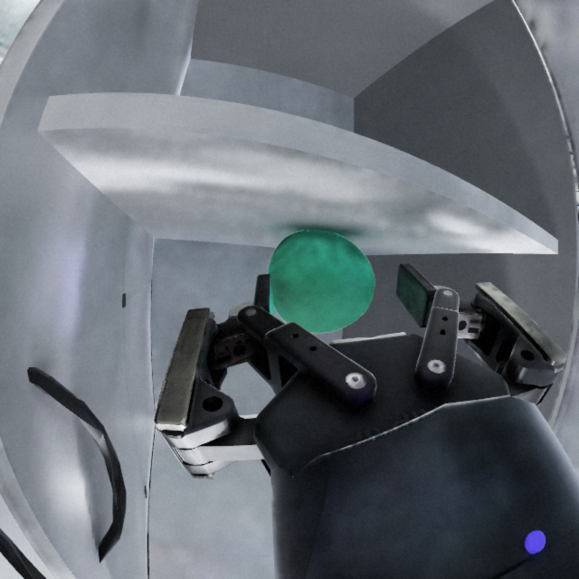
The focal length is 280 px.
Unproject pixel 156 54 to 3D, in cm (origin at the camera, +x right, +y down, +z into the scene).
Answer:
(-7.7, -13.6, 11.2)

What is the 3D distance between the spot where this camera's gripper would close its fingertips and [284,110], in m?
0.265

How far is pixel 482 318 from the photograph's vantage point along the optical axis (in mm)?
113

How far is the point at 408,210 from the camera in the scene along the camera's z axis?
0.099m

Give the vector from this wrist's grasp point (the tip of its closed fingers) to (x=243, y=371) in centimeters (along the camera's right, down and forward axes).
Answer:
(-8.1, 10.5, 15.4)

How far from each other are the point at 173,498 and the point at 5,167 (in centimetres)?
23.7

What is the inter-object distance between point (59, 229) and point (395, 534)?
0.321 ft

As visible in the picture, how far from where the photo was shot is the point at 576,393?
0.098 meters

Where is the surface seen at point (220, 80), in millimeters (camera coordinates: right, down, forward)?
(-87, -262, 282)

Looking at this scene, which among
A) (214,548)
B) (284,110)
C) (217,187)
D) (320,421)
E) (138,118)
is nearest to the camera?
(138,118)

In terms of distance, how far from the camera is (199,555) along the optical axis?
0.119m

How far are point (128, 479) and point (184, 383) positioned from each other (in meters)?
0.110

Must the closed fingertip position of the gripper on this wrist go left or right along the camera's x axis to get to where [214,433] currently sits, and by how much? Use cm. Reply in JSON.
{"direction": "left", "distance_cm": 4.7}

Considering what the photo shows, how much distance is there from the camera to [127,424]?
5.55 inches

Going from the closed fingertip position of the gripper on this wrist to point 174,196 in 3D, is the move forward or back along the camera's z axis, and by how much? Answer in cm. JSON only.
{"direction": "back", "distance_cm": 6.8}

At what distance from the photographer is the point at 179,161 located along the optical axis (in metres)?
0.066

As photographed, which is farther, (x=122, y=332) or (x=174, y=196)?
(x=122, y=332)

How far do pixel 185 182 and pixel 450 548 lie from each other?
108mm

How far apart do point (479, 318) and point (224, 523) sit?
210 millimetres

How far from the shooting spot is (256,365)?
0.400 feet

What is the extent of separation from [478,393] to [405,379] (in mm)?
24

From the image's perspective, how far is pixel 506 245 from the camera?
133mm

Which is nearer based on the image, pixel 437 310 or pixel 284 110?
pixel 437 310

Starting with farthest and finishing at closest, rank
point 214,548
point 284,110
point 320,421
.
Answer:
point 284,110, point 214,548, point 320,421

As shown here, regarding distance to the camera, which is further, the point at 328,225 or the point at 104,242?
the point at 328,225

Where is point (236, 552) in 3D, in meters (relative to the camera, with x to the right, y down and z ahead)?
(-0.035, 0.172, 0.127)

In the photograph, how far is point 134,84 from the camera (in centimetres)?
9.5
